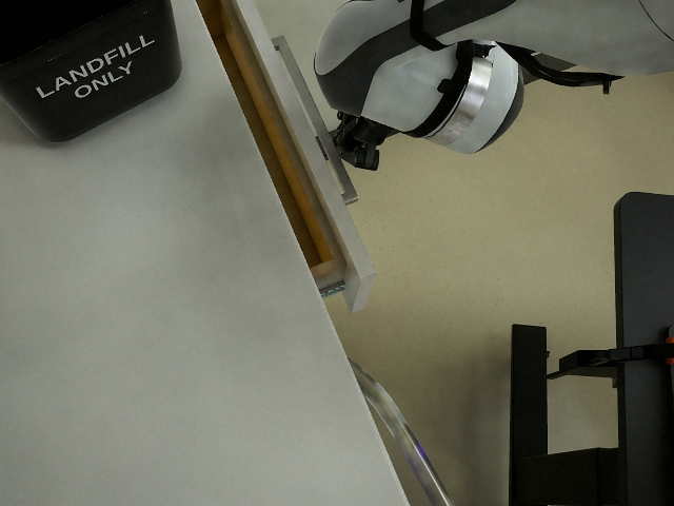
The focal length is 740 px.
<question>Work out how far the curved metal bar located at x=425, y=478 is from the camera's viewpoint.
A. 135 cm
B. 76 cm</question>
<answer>B</answer>
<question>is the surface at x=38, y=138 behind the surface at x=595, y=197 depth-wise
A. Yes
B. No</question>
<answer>B</answer>
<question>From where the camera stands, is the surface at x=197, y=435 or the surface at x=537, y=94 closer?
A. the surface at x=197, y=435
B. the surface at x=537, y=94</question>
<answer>A</answer>
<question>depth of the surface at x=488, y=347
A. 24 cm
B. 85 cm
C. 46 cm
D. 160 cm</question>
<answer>D</answer>
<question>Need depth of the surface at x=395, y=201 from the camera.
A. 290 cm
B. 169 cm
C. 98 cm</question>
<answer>B</answer>
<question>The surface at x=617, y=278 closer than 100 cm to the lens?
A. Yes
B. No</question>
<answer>A</answer>
